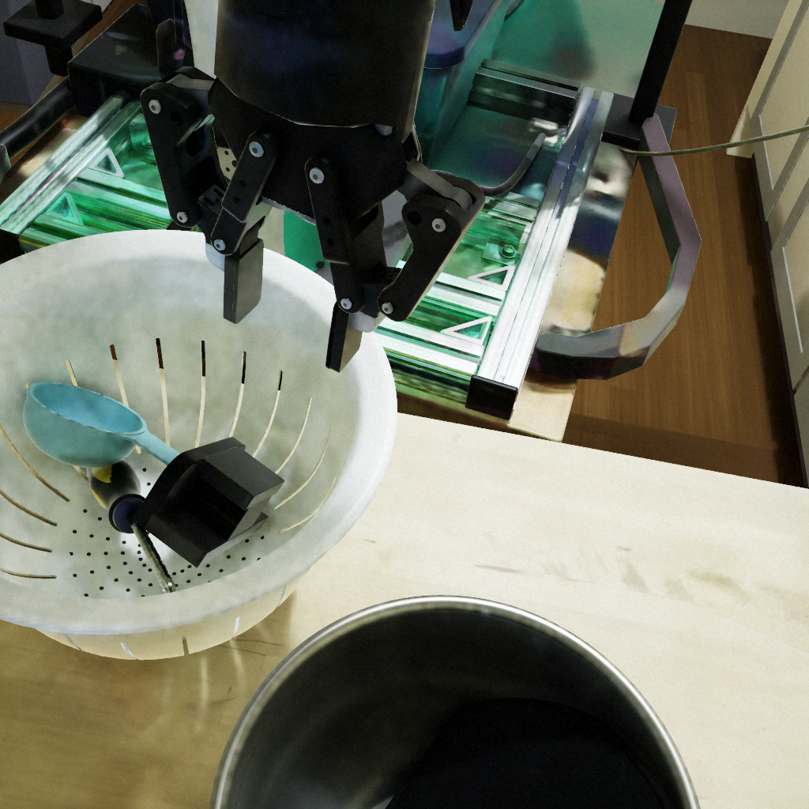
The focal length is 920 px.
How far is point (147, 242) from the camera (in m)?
0.555
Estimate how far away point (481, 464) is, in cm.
66.8
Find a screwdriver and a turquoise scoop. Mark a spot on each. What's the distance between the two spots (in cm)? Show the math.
Screwdriver: pixel (121, 498), depth ≈ 52.1 cm
Turquoise scoop: pixel (218, 496), depth ≈ 52.5 cm
Offset in the image plane ≈ 5.4 cm
Depth offset = 52.5 - 52.1 = 0.4 cm
Total distance = √(offset in the image plane² + depth offset²) = √(5.4² + 0.4²) = 5.4 cm
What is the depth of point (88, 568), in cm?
57.1
